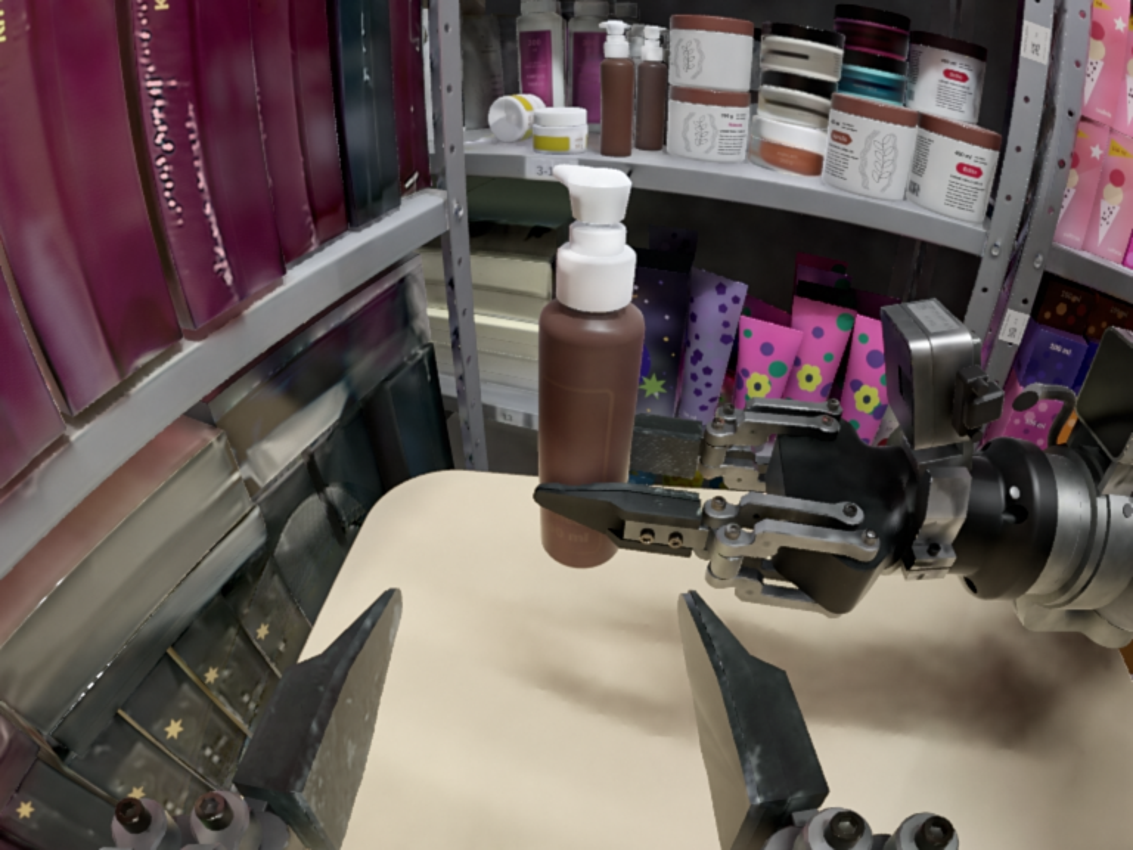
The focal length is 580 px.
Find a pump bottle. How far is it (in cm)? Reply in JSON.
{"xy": [577, 356], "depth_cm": 17.5}
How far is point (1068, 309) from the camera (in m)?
0.47
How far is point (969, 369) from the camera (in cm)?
14.8
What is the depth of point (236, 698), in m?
0.37
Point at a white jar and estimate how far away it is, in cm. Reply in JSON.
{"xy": [868, 171], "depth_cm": 48.2}
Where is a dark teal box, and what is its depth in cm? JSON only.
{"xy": [366, 24], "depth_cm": 32.0}
